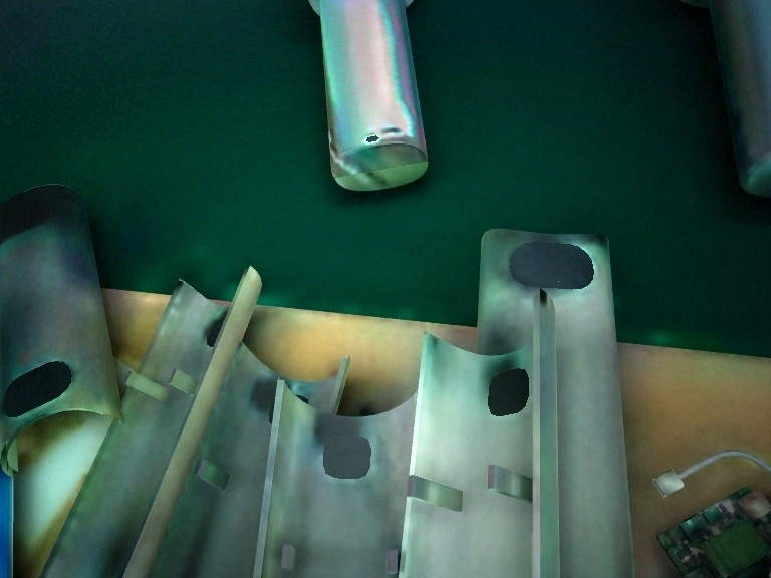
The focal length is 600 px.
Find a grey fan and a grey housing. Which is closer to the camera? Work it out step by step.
Grey fan: pixel (359, 72), depth: about 20.5 cm
Grey housing: pixel (490, 508), depth: about 11.9 cm
Compare the depths: 11.9 < 20.5
Answer: grey housing
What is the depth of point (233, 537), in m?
0.152
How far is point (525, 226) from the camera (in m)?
0.196
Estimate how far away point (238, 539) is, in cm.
15.2
